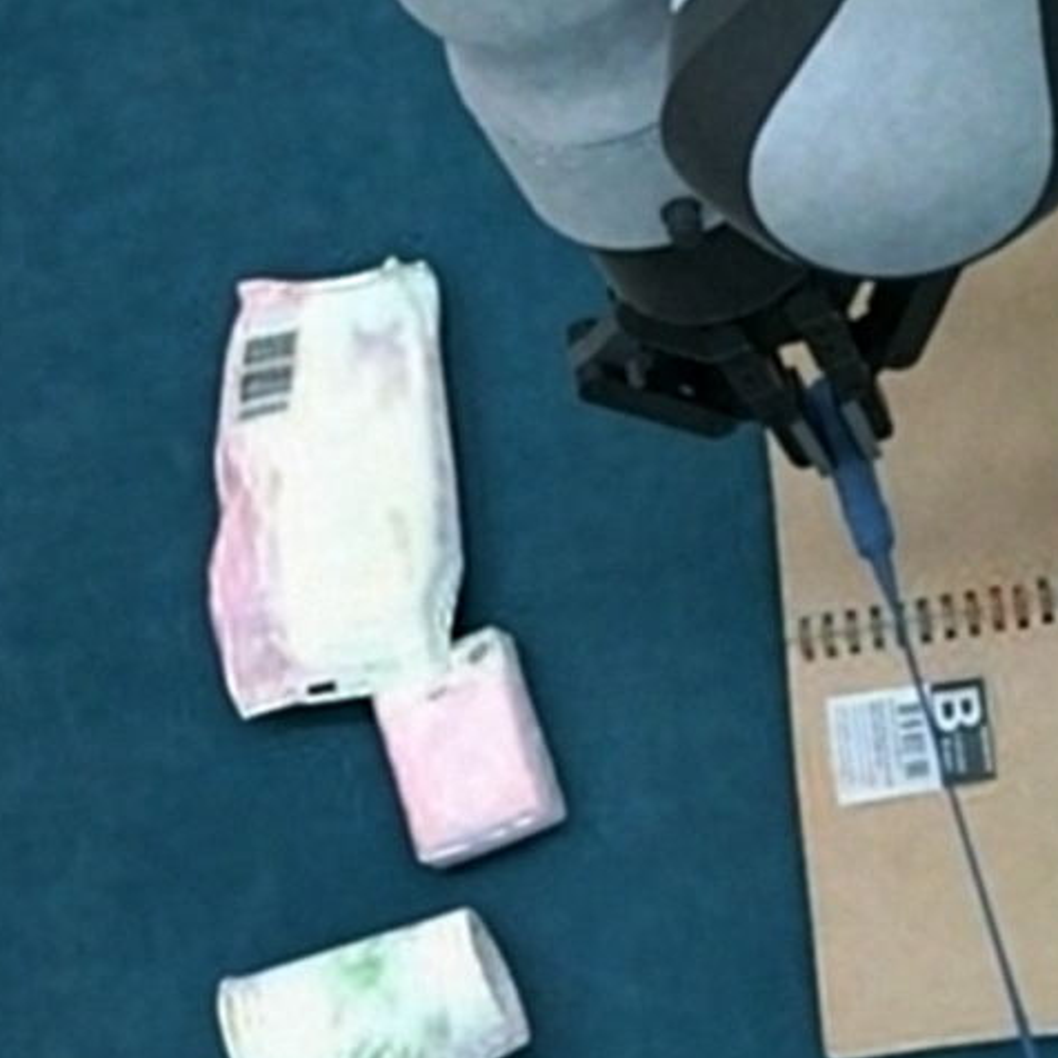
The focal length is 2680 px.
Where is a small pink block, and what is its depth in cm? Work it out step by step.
Pixel: (456, 787)
Endpoints: (442, 675), (496, 846)
Size in the image = √((496 − 442)² + (846 − 675)²) = 179 px
True size ≈ 6.6 cm
Depth = focal length × true size / size in the image = 2680 × 6.6 / 179 = 98.8 cm
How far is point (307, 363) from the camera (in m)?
1.03
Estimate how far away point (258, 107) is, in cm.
109.1
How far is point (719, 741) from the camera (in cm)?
97.1
